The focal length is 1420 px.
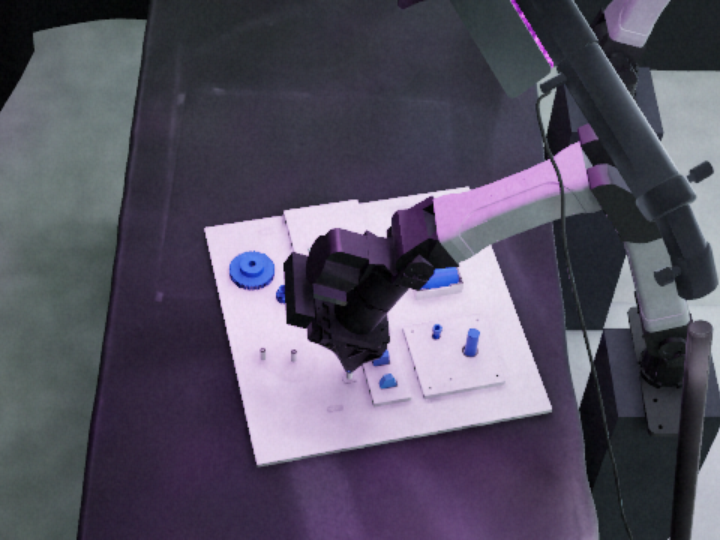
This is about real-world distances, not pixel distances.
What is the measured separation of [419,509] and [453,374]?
0.194m

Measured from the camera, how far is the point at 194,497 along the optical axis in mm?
1733

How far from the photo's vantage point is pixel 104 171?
302.8 centimetres

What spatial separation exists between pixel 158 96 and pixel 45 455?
31.70 inches

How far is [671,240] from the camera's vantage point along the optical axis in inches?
50.13

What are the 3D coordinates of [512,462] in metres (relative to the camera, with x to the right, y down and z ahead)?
(0.191, 0.241, 1.781)

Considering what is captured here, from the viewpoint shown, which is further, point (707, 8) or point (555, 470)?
point (707, 8)

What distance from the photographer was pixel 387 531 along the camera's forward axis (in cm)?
171.5

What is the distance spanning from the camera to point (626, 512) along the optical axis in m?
2.039

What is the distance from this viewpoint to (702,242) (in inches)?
50.03

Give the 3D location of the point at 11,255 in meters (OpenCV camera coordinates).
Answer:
(-0.704, -0.029, 2.881)

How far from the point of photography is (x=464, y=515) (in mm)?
1733

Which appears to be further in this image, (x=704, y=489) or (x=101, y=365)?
(x=704, y=489)

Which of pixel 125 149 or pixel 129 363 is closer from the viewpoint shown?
pixel 129 363

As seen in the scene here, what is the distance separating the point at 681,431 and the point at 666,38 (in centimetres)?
198.3

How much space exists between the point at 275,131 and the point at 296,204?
0.145 m

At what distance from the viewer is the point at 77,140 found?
3.080 m
